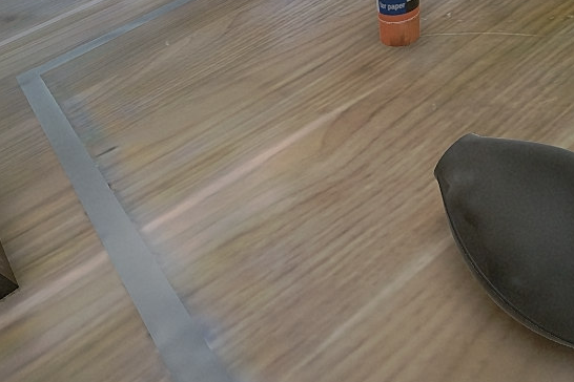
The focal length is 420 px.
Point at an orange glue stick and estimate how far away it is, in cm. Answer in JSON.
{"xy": [394, 26], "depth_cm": 26.1}
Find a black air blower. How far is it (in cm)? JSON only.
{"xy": [548, 233], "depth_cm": 11.0}
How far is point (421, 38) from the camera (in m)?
0.273
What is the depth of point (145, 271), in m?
0.192
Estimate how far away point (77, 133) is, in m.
0.276
